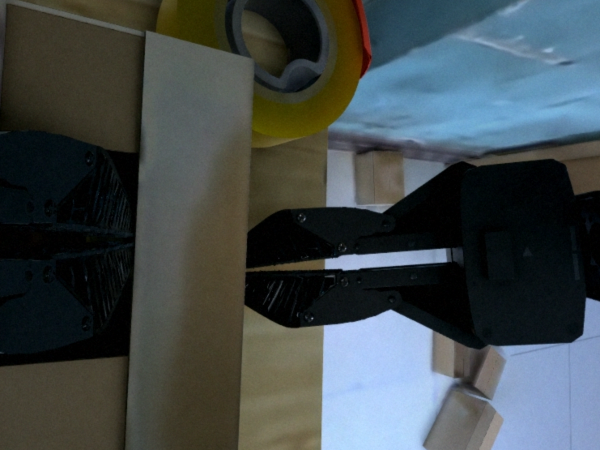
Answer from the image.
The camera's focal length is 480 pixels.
Q1. Is the carton seen at x=474, y=416 nearer the camera than the spot at x=529, y=294 is? (yes/no)
A1. No.

Q2. Of the spot at x=161, y=423 and the spot at x=394, y=164, which lies nearer to the camera?
A2. The spot at x=161, y=423 is nearer.

Q3. Tell me how far into the scene the spot at x=589, y=275 sits, measured from the camera.
A3. 20.9 centimetres from the camera.

Q4. Which is farther away in this picture, the spot at x=343, y=321 or the spot at x=385, y=151?
A4. the spot at x=385, y=151

Q5. Guess how far the spot at x=332, y=446 is from the lens.
A5. Roughly 131.7 centimetres from the viewpoint.

